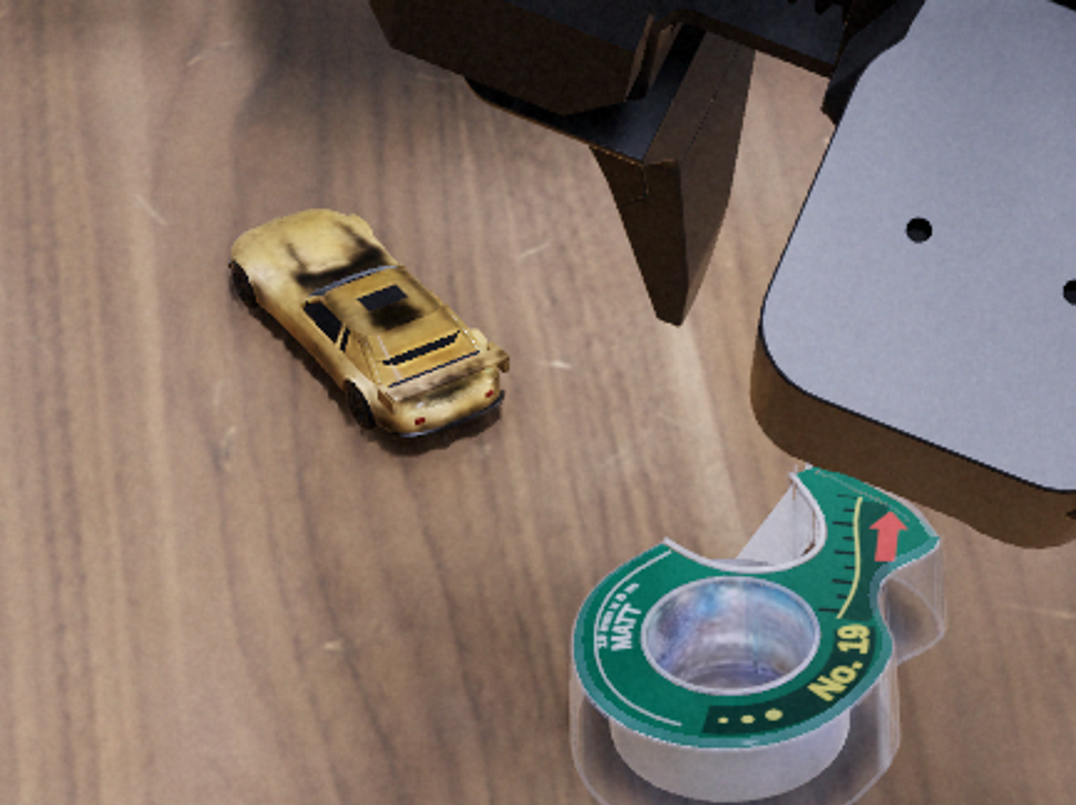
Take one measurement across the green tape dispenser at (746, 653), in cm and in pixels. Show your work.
Real size ≈ 5.8 cm
Opposite edges: (591, 590), (899, 715)
Apparent size = sqrt((899 - 591)^2 + (715 - 590)^2) = 332 px
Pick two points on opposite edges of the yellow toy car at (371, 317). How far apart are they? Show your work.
Real size ≈ 2.6 cm
Opposite edges: (325, 368), (412, 275)
Apparent size = sqrt((412 - 325)^2 + (368 - 275)^2) = 127 px
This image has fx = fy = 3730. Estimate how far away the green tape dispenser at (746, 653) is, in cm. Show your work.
Distance = focal length * real size / apparent size = 3730 * 5.8 / 332 = 65.2 cm
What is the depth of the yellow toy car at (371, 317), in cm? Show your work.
Distance = focal length * real size / apparent size = 3730 * 2.6 / 127 = 76.4 cm
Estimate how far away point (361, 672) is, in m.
0.675
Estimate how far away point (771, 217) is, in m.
0.780
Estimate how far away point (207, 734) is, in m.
0.664
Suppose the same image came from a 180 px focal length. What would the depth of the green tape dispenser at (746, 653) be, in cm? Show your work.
Distance = focal length * real size / apparent size = 180 * 5.8 / 332 = 3.1 cm
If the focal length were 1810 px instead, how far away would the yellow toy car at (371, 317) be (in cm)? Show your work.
Distance = focal length * real size / apparent size = 1810 * 2.6 / 127 = 37.1 cm
